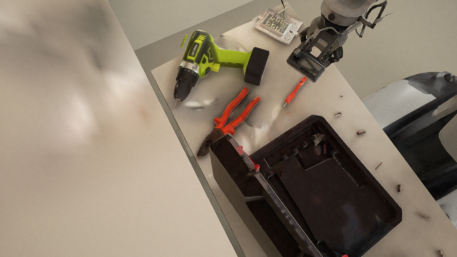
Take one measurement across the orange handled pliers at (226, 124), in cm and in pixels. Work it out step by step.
Physical size ≈ 6.1 cm
Opposite edges: (216, 117), (235, 132)
Size in pixels = √((235 - 216)² + (132 - 117)²) = 24 px
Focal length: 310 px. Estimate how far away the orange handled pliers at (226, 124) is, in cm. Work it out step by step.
Depth = focal length · physical size / size in pixels = 310 · 6.1 / 24 = 78.8 cm
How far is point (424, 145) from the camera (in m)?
1.171
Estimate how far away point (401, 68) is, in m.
1.710
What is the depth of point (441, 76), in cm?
125.4
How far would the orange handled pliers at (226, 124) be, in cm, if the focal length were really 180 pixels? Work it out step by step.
Depth = focal length · physical size / size in pixels = 180 · 6.1 / 24 = 45.8 cm
